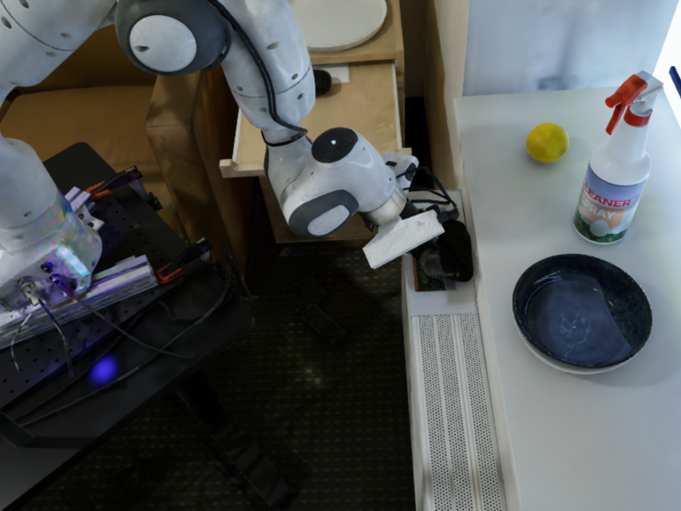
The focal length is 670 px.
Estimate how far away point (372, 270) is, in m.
2.029
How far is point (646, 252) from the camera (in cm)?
104.8
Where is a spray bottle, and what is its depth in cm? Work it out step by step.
Pixel: (607, 191)
Edge pixels: (586, 170), (643, 189)
Size in the image = sqrt((643 - 586)^2 + (189 - 170)^2) = 60 px
True size ≈ 8.3 cm
Depth = focal length * true size / size in the image = 670 * 8.3 / 60 = 92.7 cm
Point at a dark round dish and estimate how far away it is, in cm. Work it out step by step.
Pixel: (556, 309)
Edge pixels: (512, 314), (652, 314)
Size in the image = 652 - 512 = 140 px
True size ≈ 18.8 cm
Depth = focal length * true size / size in the image = 670 * 18.8 / 140 = 90.0 cm
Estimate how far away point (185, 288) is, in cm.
112.4
